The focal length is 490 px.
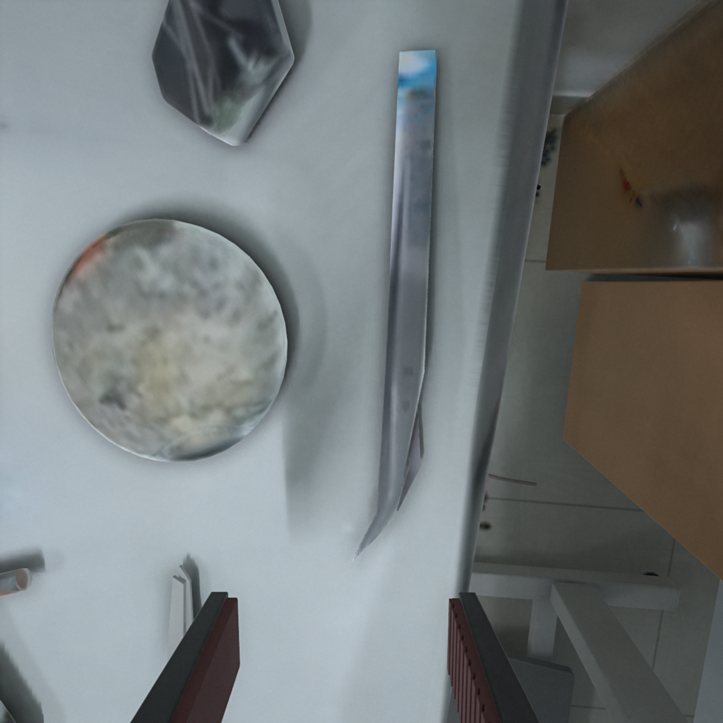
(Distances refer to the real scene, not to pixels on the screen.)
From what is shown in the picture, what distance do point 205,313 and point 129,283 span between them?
2.5cm

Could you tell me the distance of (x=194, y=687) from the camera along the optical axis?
0.340ft

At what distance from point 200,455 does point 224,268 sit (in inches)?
2.43

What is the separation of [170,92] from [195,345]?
72mm

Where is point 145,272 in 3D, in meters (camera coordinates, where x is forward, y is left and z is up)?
(0.148, 0.065, 0.027)

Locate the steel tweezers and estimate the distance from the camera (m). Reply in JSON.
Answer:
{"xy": [419, 133], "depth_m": 0.149}

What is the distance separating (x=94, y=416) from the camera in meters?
0.16

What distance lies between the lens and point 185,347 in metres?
0.15

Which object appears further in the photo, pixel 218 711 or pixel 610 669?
pixel 610 669

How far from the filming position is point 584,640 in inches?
30.41

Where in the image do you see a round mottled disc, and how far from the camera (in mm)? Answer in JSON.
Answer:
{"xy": [190, 300], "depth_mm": 149}

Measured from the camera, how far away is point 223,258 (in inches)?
5.84

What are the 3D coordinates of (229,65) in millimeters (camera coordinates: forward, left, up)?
(133, 36, 80)

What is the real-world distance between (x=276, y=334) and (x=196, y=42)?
8.3 centimetres

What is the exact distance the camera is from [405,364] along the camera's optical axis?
154 mm

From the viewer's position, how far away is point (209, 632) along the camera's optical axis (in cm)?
12.0

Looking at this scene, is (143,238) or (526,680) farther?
(526,680)

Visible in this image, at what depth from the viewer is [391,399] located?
15.6cm

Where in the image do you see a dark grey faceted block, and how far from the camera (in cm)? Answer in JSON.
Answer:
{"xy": [216, 91], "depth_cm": 13.5}
